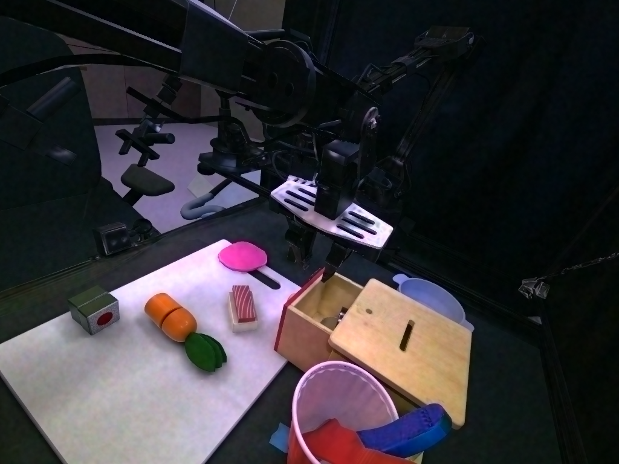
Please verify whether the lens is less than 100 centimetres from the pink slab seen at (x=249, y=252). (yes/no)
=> yes
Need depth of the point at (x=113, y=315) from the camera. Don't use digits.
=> thirty-eight centimetres
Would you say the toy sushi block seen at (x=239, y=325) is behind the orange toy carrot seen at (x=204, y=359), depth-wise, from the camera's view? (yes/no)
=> yes
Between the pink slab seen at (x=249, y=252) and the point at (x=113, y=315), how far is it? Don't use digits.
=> twenty-five centimetres
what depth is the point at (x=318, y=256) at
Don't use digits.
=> sixty-four centimetres
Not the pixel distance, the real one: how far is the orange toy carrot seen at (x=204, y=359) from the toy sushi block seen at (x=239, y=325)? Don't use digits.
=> seven centimetres
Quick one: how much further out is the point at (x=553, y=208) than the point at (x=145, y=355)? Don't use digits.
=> twenty-nine centimetres
